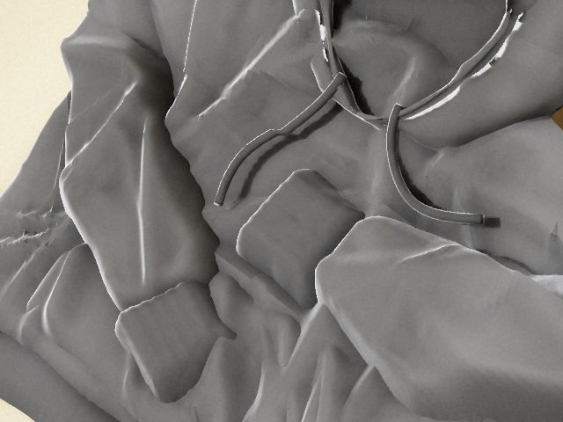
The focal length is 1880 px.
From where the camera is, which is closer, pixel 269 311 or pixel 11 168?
pixel 269 311

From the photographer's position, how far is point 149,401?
1.010 m

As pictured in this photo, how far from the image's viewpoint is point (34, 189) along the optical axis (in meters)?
1.124

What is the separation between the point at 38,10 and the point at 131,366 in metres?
0.297

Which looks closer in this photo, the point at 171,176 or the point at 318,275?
the point at 318,275

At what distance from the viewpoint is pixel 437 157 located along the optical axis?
3.204ft

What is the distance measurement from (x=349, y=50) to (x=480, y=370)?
0.710 feet

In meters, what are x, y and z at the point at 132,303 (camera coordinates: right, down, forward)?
(-0.082, 0.051, 1.028)

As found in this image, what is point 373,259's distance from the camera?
94.7cm

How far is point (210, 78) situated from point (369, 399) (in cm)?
23.6

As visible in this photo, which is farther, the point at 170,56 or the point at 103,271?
the point at 170,56

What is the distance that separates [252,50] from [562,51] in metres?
0.214

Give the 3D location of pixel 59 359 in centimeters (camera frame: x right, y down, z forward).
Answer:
(-12.5, 8.4, 106.0)

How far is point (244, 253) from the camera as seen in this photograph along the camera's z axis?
40.15 inches

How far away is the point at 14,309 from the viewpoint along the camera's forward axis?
1.090m

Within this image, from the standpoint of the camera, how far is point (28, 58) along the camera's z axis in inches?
46.99

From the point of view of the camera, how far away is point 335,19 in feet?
3.365

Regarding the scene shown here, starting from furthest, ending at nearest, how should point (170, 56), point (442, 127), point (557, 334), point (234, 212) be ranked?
1. point (170, 56)
2. point (234, 212)
3. point (442, 127)
4. point (557, 334)

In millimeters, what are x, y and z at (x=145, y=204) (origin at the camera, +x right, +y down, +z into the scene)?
(-75, -4, 1035)

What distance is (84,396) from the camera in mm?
1045

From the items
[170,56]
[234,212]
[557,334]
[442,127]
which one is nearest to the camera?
[557,334]

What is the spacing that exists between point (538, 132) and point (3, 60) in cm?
41.4

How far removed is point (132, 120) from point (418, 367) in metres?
0.254
